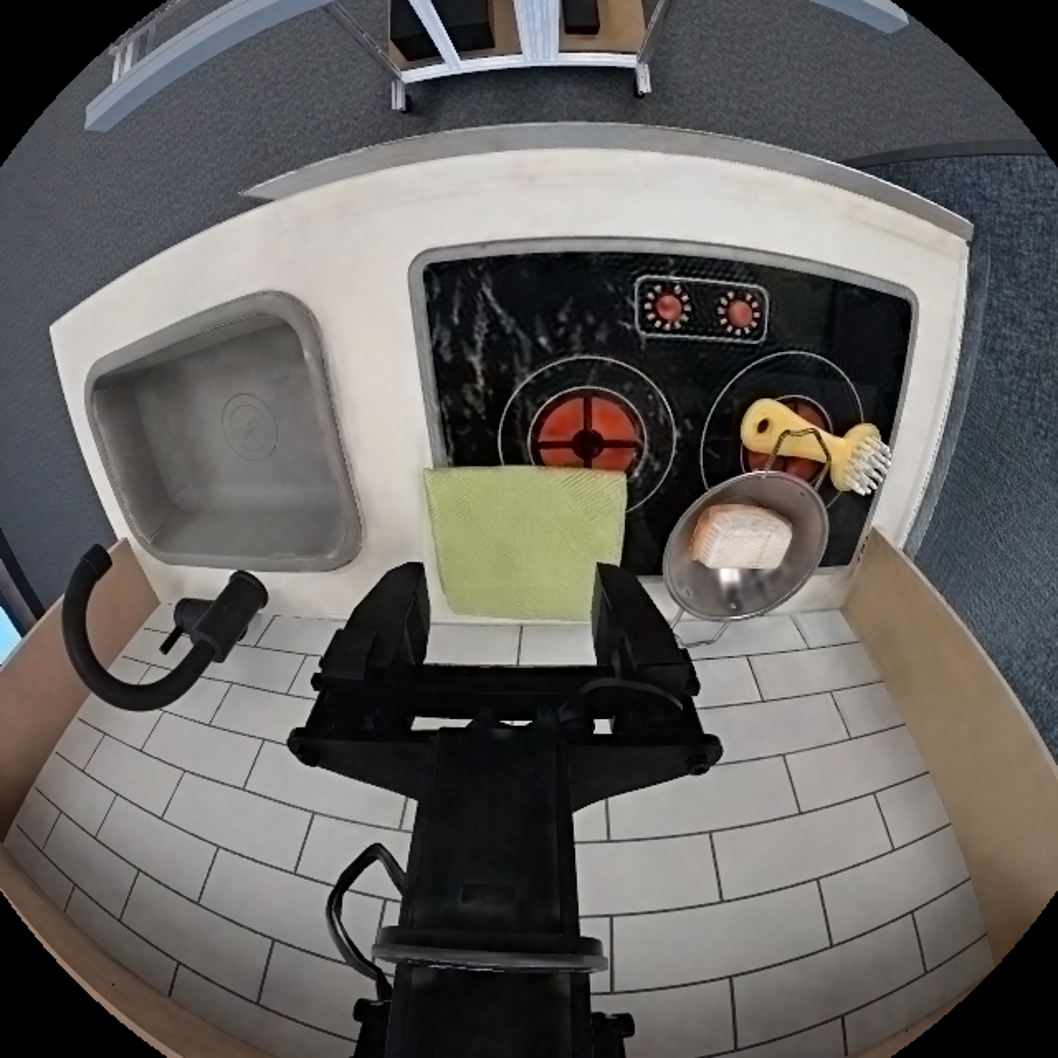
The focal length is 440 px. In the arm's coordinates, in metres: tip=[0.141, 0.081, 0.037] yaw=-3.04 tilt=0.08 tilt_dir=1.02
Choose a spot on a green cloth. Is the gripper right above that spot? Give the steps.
Green cloth: at (531, 529)
Going straight down, the gripper lands at: (526, 468)
Gap right in the image ≈ 0.003 m
Gap up in the image ≈ -0.037 m
Image right, in the arm's axes = (cos(yaw), sin(yaw)) = (cos(-3.04), sin(-3.04)) = (-0.995, -0.101)
Image up, in the arm's axes = (-sin(yaw), cos(yaw)) = (0.101, -0.995)
Move = gap right × image right + gap up × image up = 0.003 × (-0.995, -0.101) + (-0.037) × (0.101, -0.995) = (-0.007, 0.037) m
New position = tip + move = (0.141, 0.081) + (-0.007, 0.037) = (0.134, 0.118) m
Distance to move = √((-0.007)² + 0.037²) = 0.038 m
Lined up (within 0.02 m)? 0.038 ≥ 0.02, so no
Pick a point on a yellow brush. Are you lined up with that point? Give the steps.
Yellow brush: at (853, 467)
Going straight down, the gripper lands at: (526, 468)
Gap right in the image ≈ 0.176 m
Gap up in the image ≈ 0.020 m
Image right, in the arm's axes = (cos(yaw), sin(yaw)) = (cos(-3.04), sin(-3.04)) = (-0.995, -0.101)
Image up, in the arm's axes = (-sin(yaw), cos(yaw)) = (0.101, -0.995)
Move = gap right × image right + gap up × image up = 0.176 × (-0.995, -0.101) + 0.020 × (0.101, -0.995) = (-0.173, -0.038) m
New position = tip + move = (0.141, 0.081) + (-0.173, -0.038) = (-0.032, 0.043) m
Distance to move = √((-0.173)² + (-0.038)²) = 0.177 m
Lined up (within 0.02 m)? 0.177 ≥ 0.02, so no
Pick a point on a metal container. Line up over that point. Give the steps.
Metal container: at (693, 582)
Going straight down, the gripper lands at: (526, 468)
Gap right in the image ≈ 0.099 m
Gap up in the image ≈ -0.064 m
Image right, in the arm's axes = (cos(yaw), sin(yaw)) = (cos(-3.04), sin(-3.04)) = (-0.995, -0.101)
Image up, in the arm's axes = (-sin(yaw), cos(yaw)) = (0.101, -0.995)
Move = gap right × image right + gap up × image up = 0.099 × (-0.995, -0.101) + (-0.064) × (0.101, -0.995) = (-0.105, 0.054) m
New position = tip + move = (0.141, 0.081) + (-0.105, 0.054) = (0.036, 0.135) m
Distance to move = √((-0.105)² + 0.054²) = 0.118 m
Lined up to begin with (within 0.02 m)? 0.118 ≥ 0.02, so no
